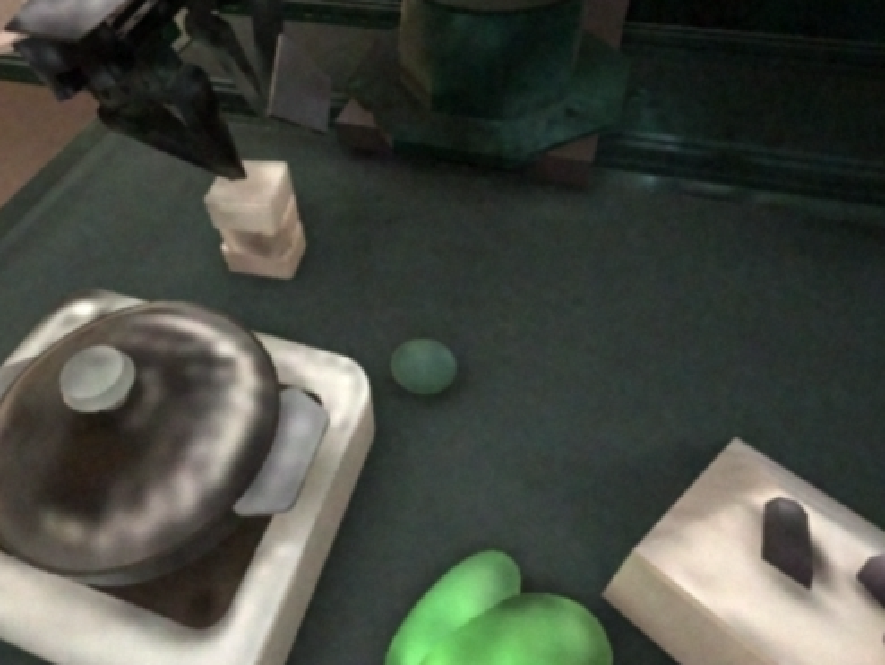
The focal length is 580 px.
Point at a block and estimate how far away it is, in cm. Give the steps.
Pixel: (260, 207)
Endpoints: (206, 193), (289, 198)
Span in the image = sqrt((289 - 206)**2 + (198 - 193)**2) = 83 px
Actual span ~ 4.8 cm
Distance = focal length * actual span / span in the image = 580 * 4.8 / 83 = 33.5 cm
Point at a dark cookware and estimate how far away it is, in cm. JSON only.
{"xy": [85, 418], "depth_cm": 21.2}
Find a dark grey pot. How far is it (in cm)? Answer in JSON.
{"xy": [310, 422], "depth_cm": 22.4}
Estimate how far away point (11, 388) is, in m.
0.243
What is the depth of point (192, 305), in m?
0.264
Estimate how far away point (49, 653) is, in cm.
21.1
